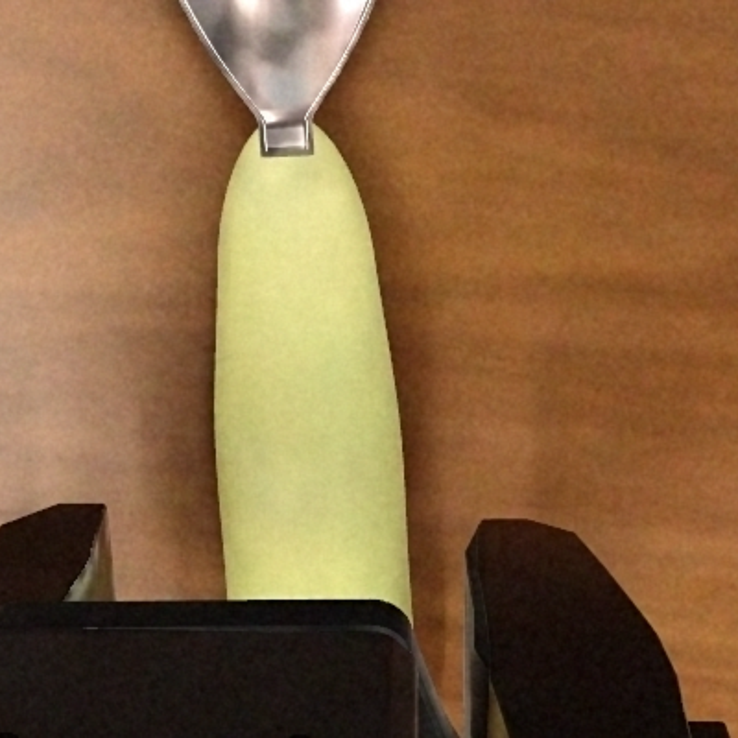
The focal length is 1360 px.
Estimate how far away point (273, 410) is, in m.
0.15
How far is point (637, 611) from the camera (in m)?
0.13
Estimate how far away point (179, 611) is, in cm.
8.5
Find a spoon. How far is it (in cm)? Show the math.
Position in the image: (303, 299)
Edge pixels: (215, 318), (381, 308)
Size in the image = sqrt((381 - 215)^2 + (318 - 308)^2) = 166 px
True size: about 1.8 cm
Distance = focal length * true size / size in the image = 1360 * 1.8 / 166 = 14.7 cm
